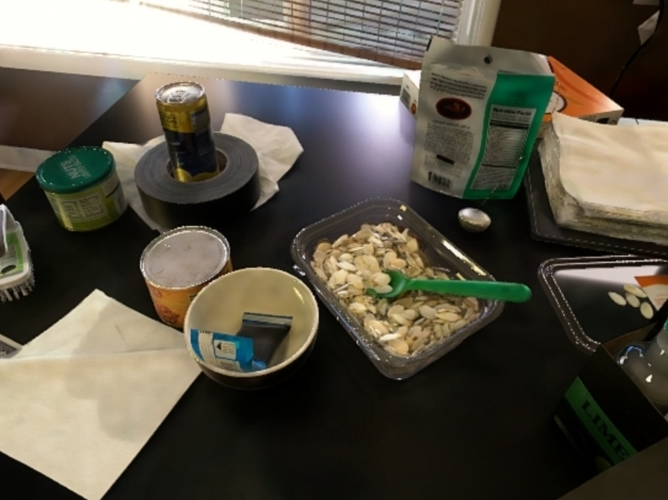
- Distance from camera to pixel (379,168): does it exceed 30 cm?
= Yes
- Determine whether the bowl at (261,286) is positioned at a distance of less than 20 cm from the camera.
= No
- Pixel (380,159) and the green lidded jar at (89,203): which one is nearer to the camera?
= green lidded jar at (89,203)
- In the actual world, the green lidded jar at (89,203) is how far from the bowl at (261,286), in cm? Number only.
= 25.2
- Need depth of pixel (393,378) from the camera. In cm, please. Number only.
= 45.1
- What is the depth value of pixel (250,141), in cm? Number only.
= 72.4
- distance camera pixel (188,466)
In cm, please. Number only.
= 39.4
